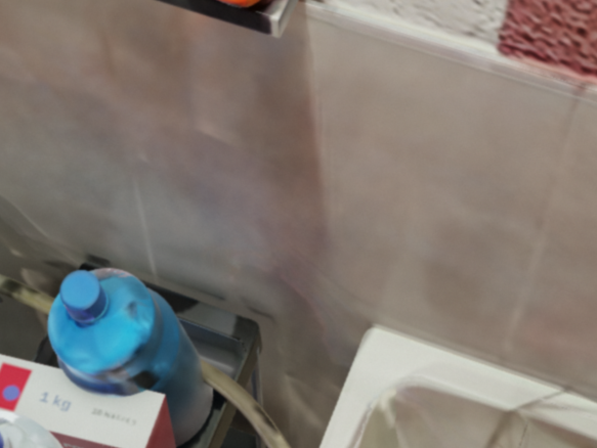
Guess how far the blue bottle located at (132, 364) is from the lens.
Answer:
980 millimeters
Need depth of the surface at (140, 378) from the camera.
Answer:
1003 millimeters
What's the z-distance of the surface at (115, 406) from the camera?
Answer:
1005 millimeters
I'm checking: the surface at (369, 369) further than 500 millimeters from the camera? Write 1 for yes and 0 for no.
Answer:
1
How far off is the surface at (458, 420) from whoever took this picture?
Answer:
1137 millimeters
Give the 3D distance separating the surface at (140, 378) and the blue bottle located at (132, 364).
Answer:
27 millimeters
